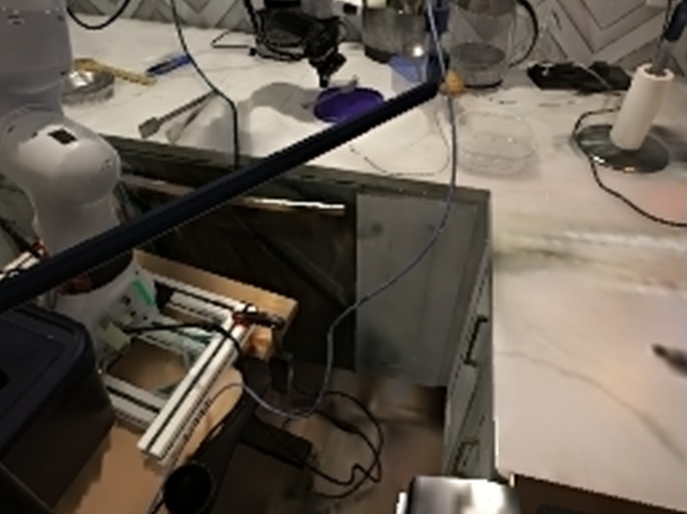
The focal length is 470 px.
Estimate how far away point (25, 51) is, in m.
0.55
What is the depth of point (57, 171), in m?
0.57
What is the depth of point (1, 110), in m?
0.61
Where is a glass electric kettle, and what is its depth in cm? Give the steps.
Position in the image: (477, 35)
Edges: (450, 34), (537, 34)
Span in pixels = 537 - 450 = 87 px
Actual span ≈ 20.8 cm
Depth = focal length × actual span / span in pixels = 470 × 20.8 / 87 = 112.4 cm
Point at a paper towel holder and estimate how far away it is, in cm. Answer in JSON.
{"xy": [640, 150], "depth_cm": 98.4}
